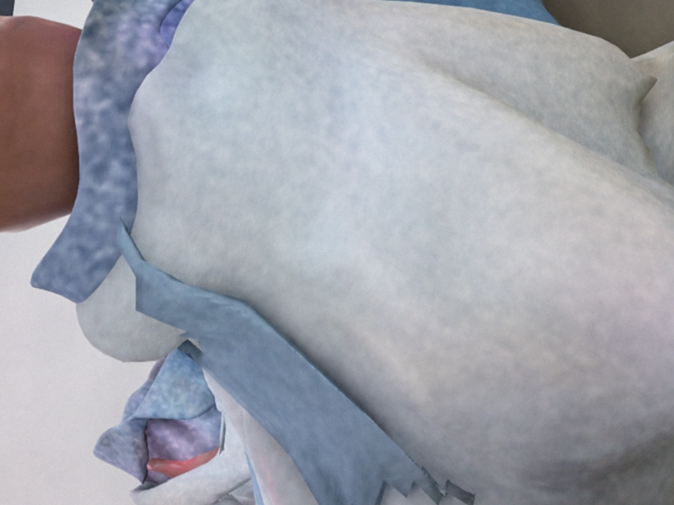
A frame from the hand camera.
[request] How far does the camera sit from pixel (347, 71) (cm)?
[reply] 13.5cm
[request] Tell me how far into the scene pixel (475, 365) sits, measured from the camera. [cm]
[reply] 10.9cm
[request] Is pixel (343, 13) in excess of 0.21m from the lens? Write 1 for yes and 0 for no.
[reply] 0
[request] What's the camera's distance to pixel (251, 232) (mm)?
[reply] 130mm
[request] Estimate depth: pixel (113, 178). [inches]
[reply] 5.4in
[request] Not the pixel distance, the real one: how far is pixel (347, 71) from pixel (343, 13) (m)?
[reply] 0.013m
